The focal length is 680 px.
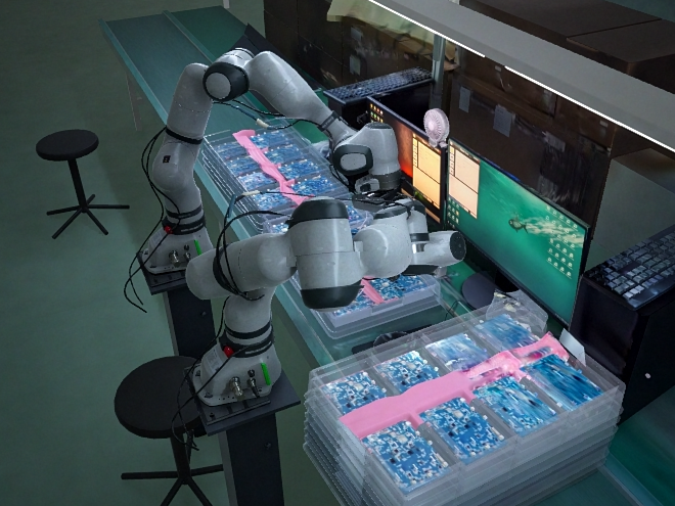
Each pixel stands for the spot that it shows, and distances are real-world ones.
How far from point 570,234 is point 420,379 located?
532 mm

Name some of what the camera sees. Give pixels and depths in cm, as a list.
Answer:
- pink foam strip (438, 393): 141.4 cm
- black keyboard (633, 284): 148.1 cm

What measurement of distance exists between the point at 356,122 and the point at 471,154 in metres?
0.62

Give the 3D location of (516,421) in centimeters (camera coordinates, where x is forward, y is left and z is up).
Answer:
(136.9, -35.6, -33.4)

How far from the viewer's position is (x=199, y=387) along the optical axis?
66.83 inches

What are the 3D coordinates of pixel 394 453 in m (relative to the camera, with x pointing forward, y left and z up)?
(1.291, -0.106, -0.376)

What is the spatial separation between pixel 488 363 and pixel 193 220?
102.7 cm

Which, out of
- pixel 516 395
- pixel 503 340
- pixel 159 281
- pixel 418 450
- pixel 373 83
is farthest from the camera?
pixel 373 83

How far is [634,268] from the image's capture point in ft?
5.04

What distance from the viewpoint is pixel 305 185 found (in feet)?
8.07

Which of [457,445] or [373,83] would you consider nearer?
[457,445]

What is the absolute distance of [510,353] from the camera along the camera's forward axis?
4.989ft

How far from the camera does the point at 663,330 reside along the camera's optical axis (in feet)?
4.96

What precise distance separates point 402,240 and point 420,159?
889 mm

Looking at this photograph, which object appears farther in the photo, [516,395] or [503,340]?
[503,340]

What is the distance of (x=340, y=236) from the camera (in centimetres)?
126.1

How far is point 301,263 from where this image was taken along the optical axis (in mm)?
1273

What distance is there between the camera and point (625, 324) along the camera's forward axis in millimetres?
1473
